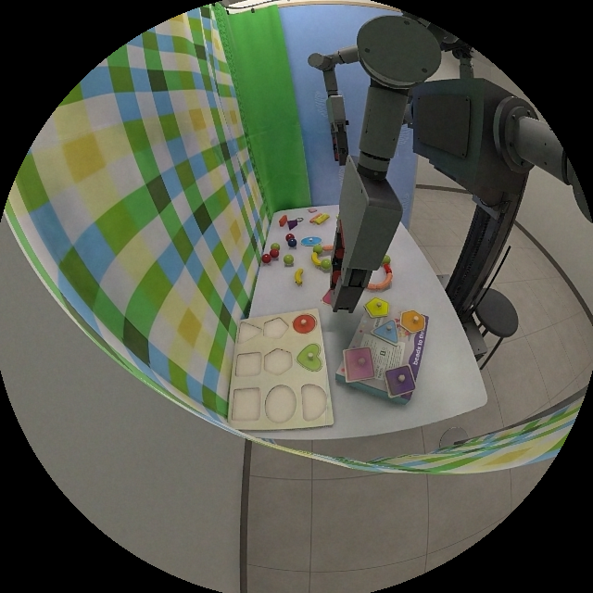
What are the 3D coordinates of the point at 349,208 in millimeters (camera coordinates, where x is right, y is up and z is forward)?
(78, 128, 283)

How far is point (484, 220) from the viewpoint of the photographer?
0.518 meters

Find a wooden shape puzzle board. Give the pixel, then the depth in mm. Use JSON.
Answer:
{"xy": [286, 395], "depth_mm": 413}

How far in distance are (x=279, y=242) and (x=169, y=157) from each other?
22.59 inches

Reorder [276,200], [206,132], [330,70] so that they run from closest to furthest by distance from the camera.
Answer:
1. [206,132]
2. [330,70]
3. [276,200]

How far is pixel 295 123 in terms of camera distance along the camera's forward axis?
704 millimetres

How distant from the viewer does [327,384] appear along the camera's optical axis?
41.2 centimetres

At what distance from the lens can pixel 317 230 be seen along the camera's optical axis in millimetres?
842

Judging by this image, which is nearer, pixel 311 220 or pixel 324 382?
pixel 324 382

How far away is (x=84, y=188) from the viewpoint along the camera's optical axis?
4.89 inches

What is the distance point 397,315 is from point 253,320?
0.374 m

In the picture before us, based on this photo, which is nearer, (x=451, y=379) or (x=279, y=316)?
(x=451, y=379)

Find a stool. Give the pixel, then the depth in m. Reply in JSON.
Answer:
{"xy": [490, 308], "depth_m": 0.745}

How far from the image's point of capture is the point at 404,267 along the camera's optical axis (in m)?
0.626

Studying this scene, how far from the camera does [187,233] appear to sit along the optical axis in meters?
0.348

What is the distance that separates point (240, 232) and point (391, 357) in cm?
50.5

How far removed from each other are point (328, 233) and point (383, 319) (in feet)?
1.549

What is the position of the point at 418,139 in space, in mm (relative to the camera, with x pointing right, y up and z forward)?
(363, 468, 429)

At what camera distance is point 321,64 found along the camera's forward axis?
0.407m

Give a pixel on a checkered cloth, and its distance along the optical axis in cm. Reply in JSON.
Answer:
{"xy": [222, 416], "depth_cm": 37.5}
